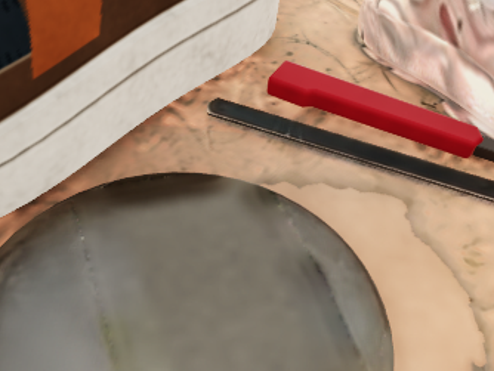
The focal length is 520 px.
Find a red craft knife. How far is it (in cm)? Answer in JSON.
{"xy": [371, 110], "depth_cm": 24.6}
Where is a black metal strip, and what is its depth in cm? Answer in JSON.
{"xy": [448, 179], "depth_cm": 23.6}
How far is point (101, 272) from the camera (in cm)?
17.3
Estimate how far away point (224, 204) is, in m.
0.199
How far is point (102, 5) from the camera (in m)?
0.183
